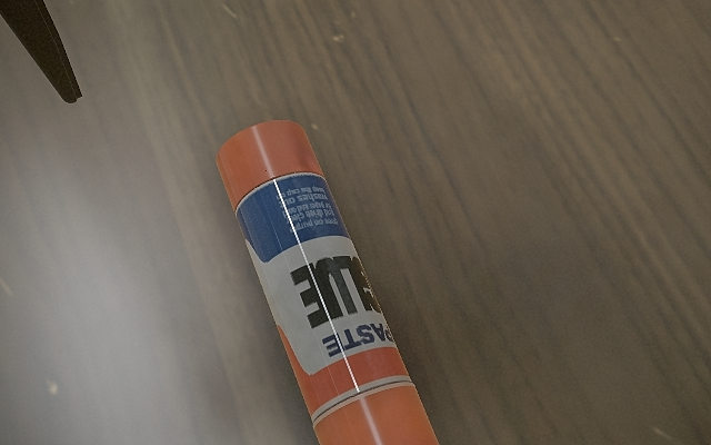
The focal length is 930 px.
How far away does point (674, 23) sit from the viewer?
0.995ft

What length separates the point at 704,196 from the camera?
27.6cm

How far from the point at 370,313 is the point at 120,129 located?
102 mm

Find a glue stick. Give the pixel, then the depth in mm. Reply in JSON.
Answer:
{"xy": [334, 284], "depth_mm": 231}

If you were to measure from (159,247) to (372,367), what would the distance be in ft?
0.254

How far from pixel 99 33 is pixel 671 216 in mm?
185

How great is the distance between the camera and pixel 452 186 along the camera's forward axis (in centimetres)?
27.5

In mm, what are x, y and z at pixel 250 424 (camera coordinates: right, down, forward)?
(-27, 53, 243)

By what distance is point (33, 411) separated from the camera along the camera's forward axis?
0.242 m

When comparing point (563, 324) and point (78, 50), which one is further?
point (78, 50)

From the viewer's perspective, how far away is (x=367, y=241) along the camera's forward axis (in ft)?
0.874

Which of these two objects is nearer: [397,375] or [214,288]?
[397,375]

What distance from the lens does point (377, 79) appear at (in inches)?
11.42

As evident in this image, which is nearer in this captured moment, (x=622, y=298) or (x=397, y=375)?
(x=397, y=375)

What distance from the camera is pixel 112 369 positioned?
24.8 centimetres

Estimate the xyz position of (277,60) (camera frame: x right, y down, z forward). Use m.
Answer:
(-0.025, -0.051, 0.292)

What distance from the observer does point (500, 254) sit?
0.873 ft

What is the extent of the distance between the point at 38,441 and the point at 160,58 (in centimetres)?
12.1
